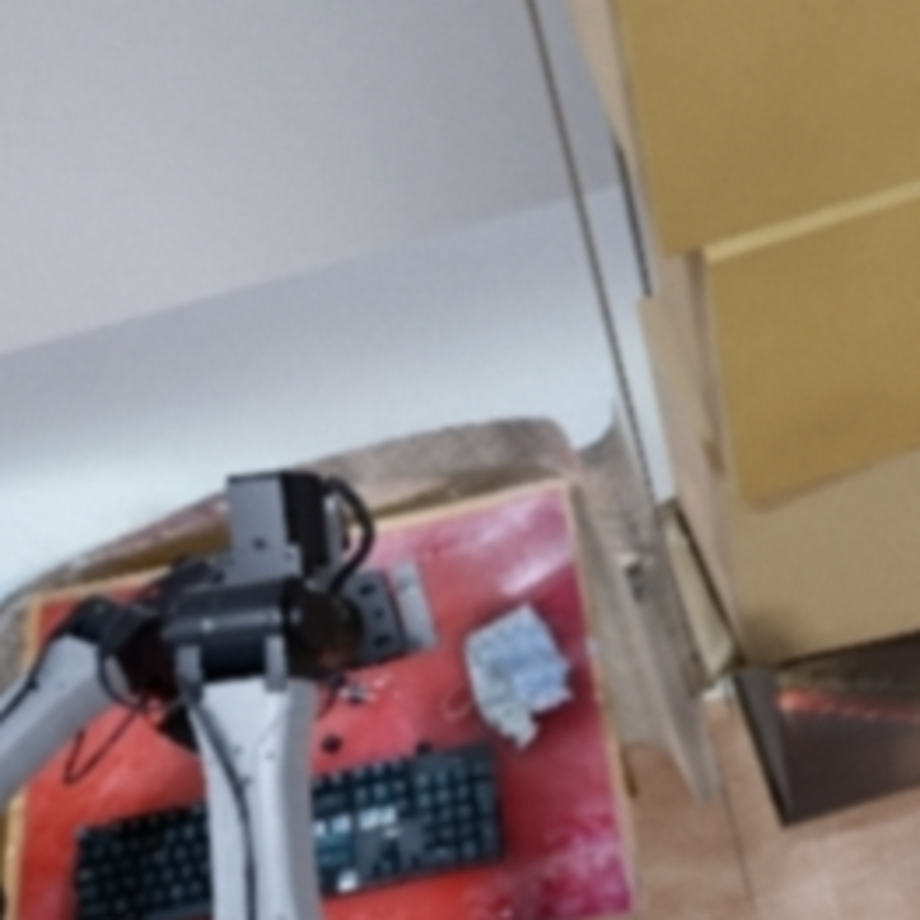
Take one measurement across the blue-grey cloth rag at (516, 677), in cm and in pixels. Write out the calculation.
Real size: about 10.2 cm
Edge pixels: (477, 703), (555, 653)
Size in pixels = sqrt((555 - 477)^2 + (703 - 653)^2) = 93 px
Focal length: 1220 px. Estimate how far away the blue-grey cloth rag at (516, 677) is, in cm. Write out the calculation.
Depth = focal length * real size / size in pixels = 1220 * 10.2 / 93 = 133.8 cm
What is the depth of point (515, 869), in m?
1.198
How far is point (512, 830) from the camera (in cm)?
121.7
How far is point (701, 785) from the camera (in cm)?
197.8
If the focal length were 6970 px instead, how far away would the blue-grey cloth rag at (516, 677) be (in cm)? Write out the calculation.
Depth = focal length * real size / size in pixels = 6970 * 10.2 / 93 = 764.5 cm
